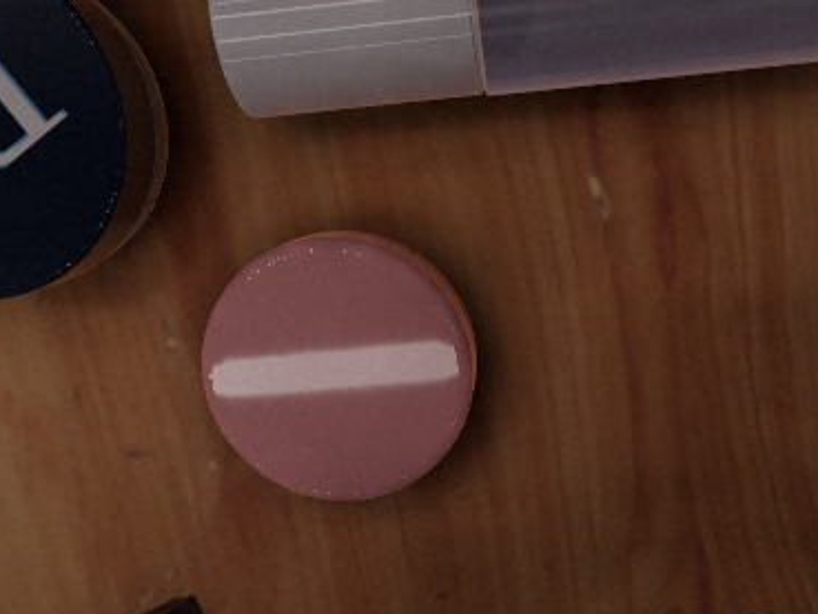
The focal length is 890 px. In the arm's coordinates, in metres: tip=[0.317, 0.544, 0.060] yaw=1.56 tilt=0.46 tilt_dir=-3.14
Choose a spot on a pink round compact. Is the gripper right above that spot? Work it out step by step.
Pink round compact: pixel (360, 393)
Spot straight below the gripper: (489, 457)
Gap right in the picture ≈ -0.026 m
Gap up in the picture ≈ 0.020 m
Picture right, in the arm's axes = (cos(yaw), sin(yaw)) = (cos(1.56), sin(1.56)) = (0.011, 1.000)
Picture up, in the arm's axes = (-sin(yaw), cos(yaw)) = (-1.000, 0.011)
Move = gap right · picture right + gap up · picture up = -0.026 · (0.011, 1.000) + 0.020 · (-1.000, 0.011) = (-0.020, -0.026) m
Target = tip + move = (0.317, 0.544) + (-0.020, -0.026) = (0.297, 0.518) m
Distance to move = √((-0.020)² + (-0.026)²) = 0.033 m
Lined up (within 0.02 m)? 0.033 ≥ 0.02, so no
